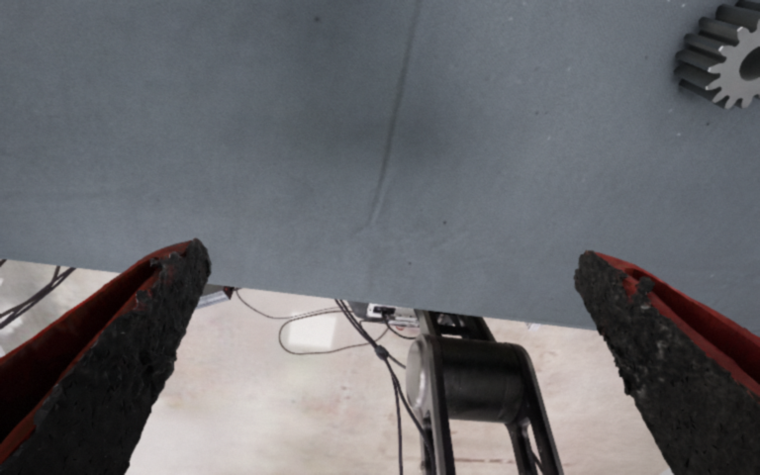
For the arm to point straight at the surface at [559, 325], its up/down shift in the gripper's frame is 160 mm down.
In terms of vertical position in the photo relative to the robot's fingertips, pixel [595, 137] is further up.
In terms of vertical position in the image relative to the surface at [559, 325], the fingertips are further up.
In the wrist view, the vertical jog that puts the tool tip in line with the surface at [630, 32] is 48 mm up.
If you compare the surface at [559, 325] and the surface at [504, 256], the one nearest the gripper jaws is the surface at [504, 256].
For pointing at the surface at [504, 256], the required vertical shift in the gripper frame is down.
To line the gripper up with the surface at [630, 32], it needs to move 115 mm right.
